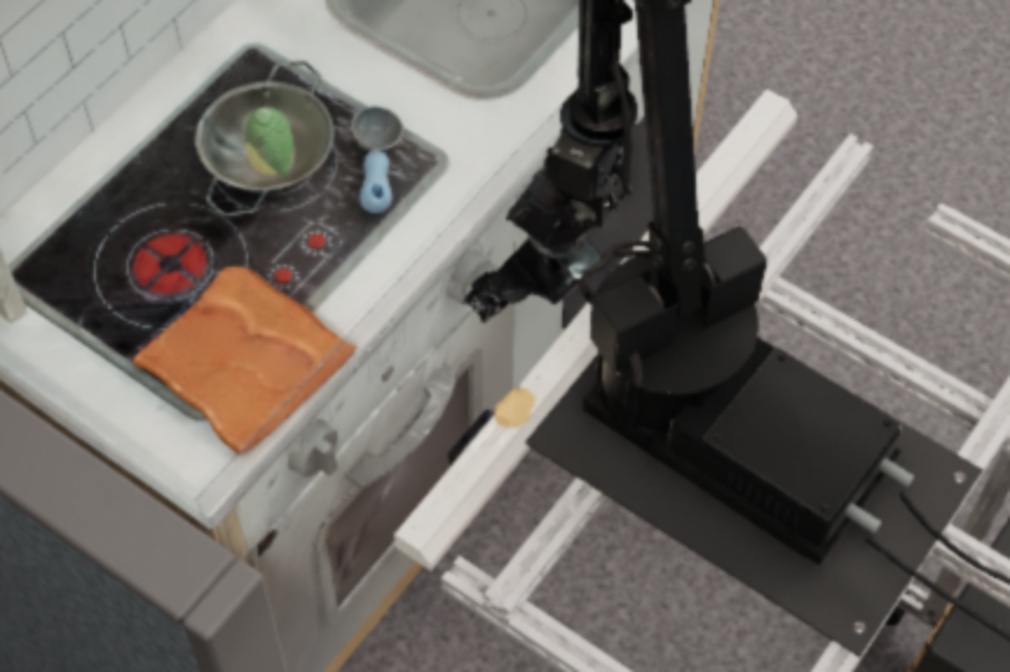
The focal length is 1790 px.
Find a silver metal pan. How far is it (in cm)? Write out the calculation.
Position in the image: (235, 167)
Edge pixels: (209, 172), (320, 100)
Span in pixels = √((320 - 209)² + (172 - 100)²) = 132 px
True span ≈ 9.9 cm
Depth = focal length · true span / span in pixels = 1790 · 9.9 / 132 = 134.2 cm
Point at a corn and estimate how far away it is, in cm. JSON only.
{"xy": [261, 139], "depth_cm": 126.8}
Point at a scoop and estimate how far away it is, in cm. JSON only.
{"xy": [378, 122], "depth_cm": 131.9}
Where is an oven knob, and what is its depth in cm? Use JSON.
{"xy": [322, 441], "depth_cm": 123.7}
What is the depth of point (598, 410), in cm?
118.4
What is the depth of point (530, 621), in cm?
114.8
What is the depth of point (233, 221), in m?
1.28
